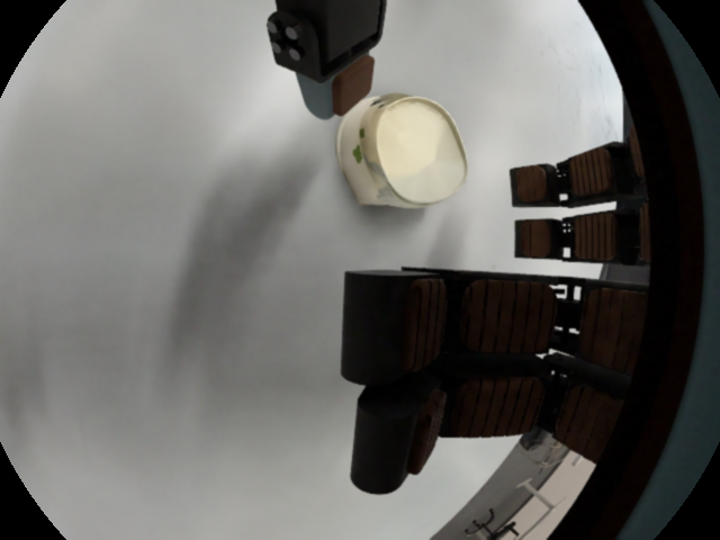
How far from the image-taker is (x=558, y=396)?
6.0 centimetres

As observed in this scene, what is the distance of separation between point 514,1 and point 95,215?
1.337 feet

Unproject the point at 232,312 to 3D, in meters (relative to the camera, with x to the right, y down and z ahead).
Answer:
(-0.071, 0.023, 0.141)

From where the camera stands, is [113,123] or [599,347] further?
[113,123]

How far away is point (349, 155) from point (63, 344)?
0.718 feet

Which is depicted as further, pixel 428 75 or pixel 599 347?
pixel 428 75

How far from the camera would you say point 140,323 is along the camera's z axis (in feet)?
0.395

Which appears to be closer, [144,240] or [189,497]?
[144,240]

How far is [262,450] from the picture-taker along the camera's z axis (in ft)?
0.550

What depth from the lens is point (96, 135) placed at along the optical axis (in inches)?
3.44

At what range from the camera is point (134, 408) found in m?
0.125

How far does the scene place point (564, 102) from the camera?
0.208m

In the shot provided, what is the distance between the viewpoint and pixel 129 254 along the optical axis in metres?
0.112

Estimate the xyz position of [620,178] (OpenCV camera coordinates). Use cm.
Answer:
(9.7, -3.4, 6.6)

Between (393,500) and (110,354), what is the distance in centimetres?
32.5

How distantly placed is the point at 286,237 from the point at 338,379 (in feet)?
0.328

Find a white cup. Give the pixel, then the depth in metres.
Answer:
[387,164], 0.123 metres

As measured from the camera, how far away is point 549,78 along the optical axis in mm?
193
